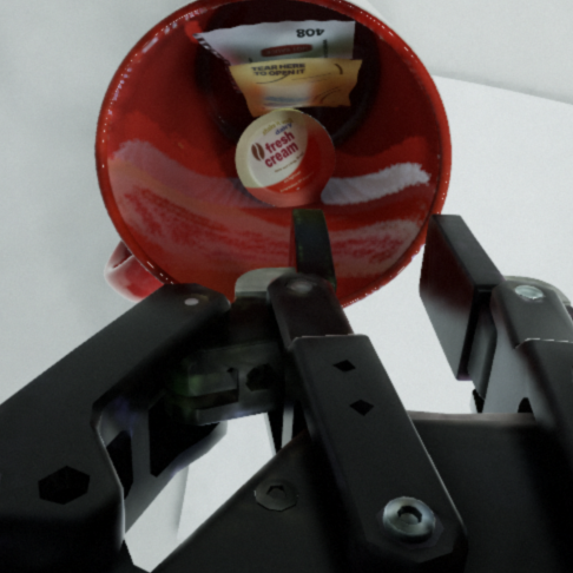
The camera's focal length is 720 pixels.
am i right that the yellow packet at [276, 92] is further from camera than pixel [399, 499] Yes
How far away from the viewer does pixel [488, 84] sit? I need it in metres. 0.277 m or so.
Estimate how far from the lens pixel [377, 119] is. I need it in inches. It's 10.2 in away.
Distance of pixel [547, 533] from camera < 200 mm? Yes
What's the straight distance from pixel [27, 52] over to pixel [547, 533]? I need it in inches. Best guess: 10.3 in.
